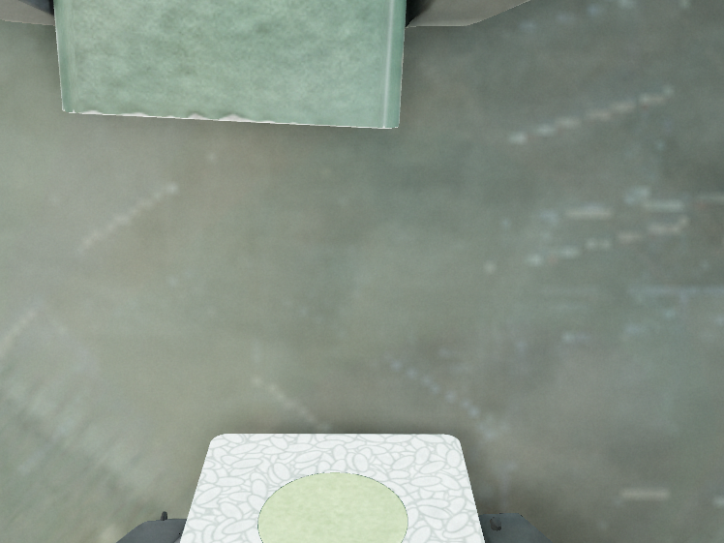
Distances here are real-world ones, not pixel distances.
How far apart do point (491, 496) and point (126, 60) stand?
4.07 inches

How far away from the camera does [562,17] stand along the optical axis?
11.1 centimetres

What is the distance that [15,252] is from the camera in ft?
0.411

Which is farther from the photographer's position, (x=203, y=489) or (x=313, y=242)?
(x=313, y=242)

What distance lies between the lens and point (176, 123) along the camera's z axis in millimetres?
117

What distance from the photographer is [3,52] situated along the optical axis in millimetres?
113

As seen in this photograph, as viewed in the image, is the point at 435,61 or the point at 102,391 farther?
the point at 102,391

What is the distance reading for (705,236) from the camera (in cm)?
12.4

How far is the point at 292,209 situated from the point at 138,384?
0.142ft

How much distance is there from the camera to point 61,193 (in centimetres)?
12.1

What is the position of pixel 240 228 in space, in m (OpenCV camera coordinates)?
(-0.020, -0.007, 0.123)

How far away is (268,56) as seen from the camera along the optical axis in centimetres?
7.7

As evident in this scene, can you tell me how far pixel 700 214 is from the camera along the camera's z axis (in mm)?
122

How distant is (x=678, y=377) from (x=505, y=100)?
0.193ft

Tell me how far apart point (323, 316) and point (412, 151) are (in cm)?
3.2

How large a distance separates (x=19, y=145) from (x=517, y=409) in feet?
0.313

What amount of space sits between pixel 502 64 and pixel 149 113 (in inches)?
2.28

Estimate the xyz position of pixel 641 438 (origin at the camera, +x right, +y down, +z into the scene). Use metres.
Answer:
(0.051, 0.030, 0.138)

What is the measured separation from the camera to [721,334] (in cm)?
13.0

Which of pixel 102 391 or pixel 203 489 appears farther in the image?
pixel 102 391

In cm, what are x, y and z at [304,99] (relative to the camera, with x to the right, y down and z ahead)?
(-0.6, -1.8, 7.9)
